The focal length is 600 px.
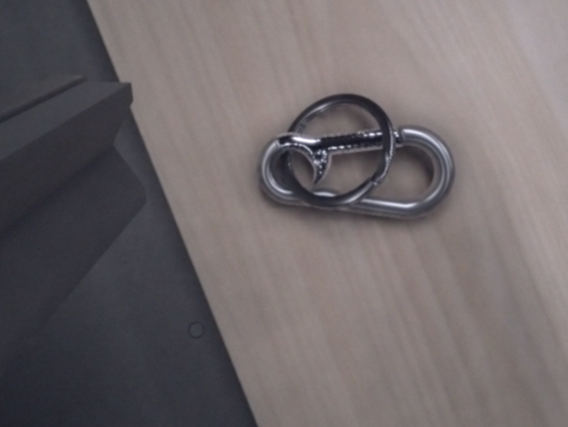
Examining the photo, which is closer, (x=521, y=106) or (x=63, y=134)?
(x=63, y=134)

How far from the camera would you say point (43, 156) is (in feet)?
0.241

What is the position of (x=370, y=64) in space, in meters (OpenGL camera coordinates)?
(0.022, 0.039, -0.153)

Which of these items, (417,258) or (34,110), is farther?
(417,258)

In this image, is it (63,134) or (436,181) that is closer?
(63,134)

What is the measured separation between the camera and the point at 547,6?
0.146 m

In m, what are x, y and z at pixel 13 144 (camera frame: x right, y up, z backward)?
(-0.030, 0.008, -0.070)

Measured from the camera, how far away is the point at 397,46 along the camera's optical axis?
0.152m

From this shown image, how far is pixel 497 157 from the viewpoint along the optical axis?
148 millimetres

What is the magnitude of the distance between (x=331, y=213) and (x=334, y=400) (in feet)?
0.156

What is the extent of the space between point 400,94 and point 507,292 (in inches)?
2.26

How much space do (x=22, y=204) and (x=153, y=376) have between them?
0.330 m

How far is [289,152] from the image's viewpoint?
5.94 inches

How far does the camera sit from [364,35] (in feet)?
0.502

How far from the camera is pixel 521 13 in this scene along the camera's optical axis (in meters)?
0.147

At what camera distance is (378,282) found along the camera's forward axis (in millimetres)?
153

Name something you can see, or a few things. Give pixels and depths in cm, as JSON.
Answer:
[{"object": "silver snap hook", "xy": [423, 202], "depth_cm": 14.5}]

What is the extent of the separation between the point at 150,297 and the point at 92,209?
30.5 cm
